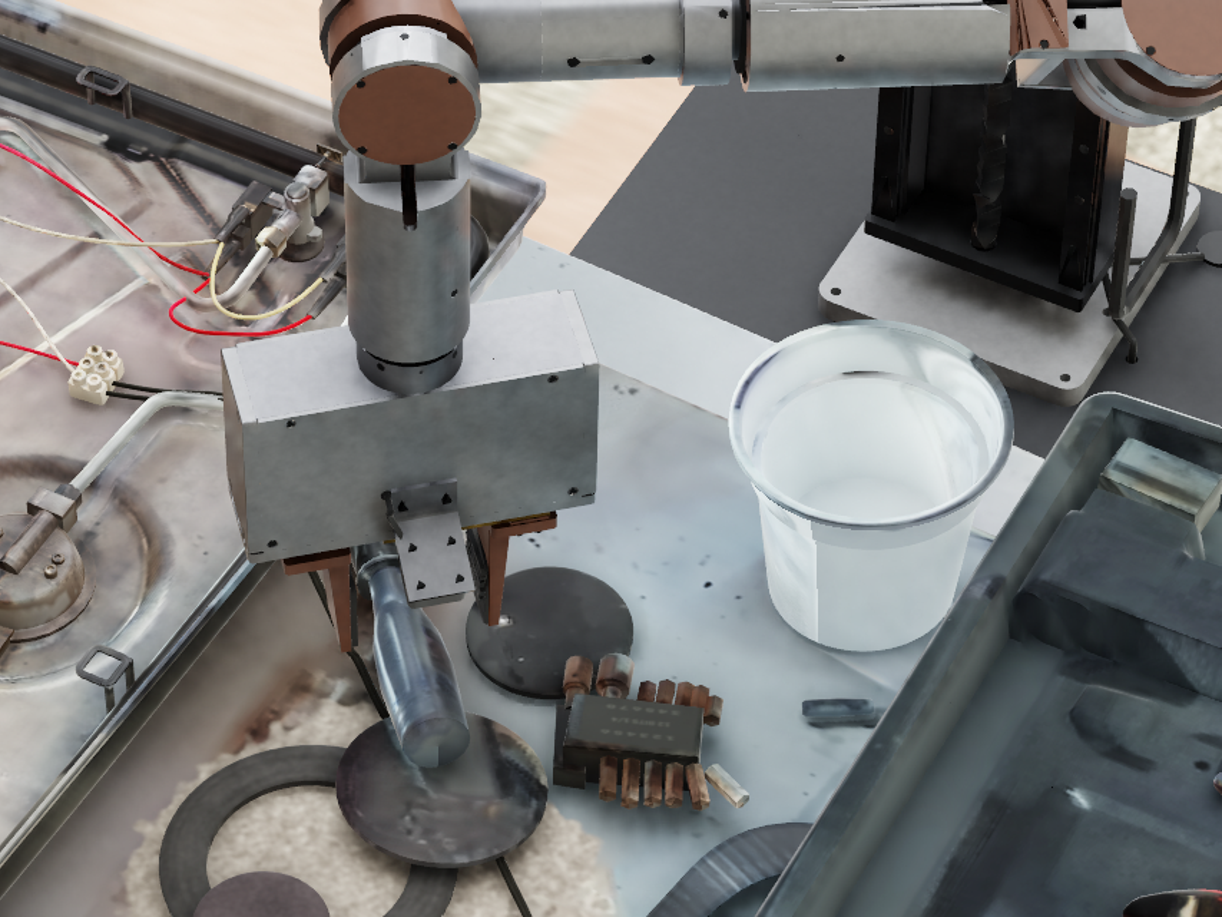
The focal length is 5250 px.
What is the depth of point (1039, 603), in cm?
219.9
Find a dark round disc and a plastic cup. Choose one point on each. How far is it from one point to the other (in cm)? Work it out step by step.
Dark round disc: pixel (400, 797), depth ≈ 221.3 cm
Plastic cup: pixel (898, 456), depth ≈ 230.2 cm
Gap in the image plane ≈ 26.1 cm
Depth gap = 230.2 − 221.3 = 8.9 cm
Distance = √(gap in the image plane² + depth gap²) = √(26.1² + 8.9²) = 27.6 cm
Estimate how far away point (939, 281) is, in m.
3.097
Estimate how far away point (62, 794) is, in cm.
218.0
